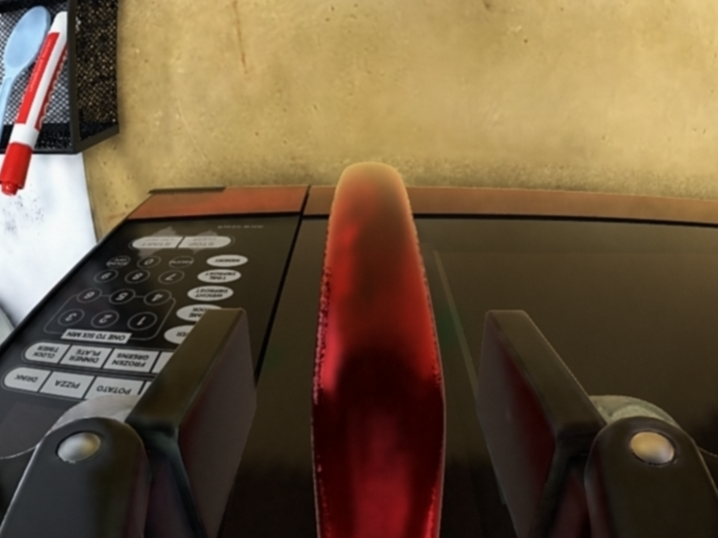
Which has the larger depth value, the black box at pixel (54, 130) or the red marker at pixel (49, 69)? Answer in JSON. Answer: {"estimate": "black box"}
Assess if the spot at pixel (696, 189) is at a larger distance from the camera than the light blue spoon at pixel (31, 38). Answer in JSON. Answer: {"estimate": true}
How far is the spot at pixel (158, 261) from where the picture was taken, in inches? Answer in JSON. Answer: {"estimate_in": 7.5}
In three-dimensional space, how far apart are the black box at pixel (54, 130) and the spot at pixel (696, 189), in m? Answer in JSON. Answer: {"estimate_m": 0.485}
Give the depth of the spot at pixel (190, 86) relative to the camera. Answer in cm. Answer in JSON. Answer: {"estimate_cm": 27.2}
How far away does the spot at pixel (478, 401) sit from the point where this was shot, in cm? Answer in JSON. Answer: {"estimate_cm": 8.4}
